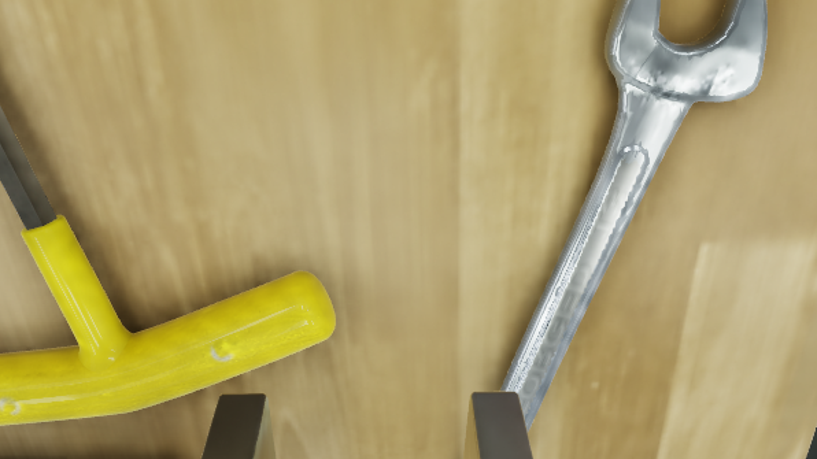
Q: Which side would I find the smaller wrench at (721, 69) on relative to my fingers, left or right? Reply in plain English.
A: Right, as far as I can tell.
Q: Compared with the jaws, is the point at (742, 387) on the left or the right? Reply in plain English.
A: It's right for the point at (742, 387).
